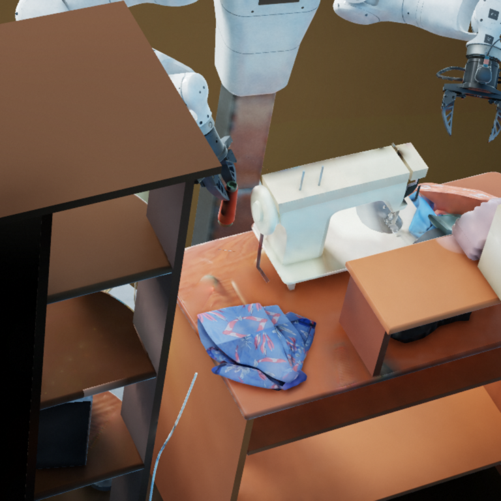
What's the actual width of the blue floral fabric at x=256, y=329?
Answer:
About 0.2 metres, judging by the image.
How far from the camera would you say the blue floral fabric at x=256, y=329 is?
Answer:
I'd say 3.7 metres.
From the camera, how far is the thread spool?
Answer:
The depth is 3.8 metres.
